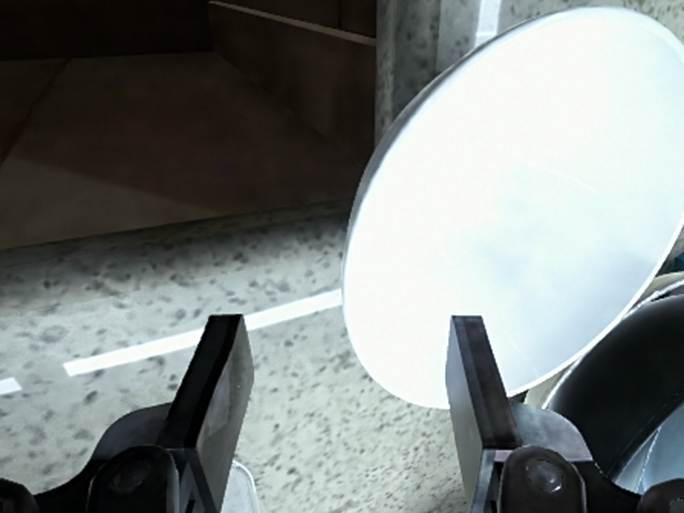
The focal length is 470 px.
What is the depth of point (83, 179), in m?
0.29
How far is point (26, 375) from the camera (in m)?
0.16
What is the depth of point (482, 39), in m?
0.17
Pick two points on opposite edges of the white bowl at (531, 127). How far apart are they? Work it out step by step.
Actual span ≈ 12.3 cm
Edges: (362, 362), (682, 43)
Span in the image = √((682 - 362)² + (362 - 43)²) = 452 px
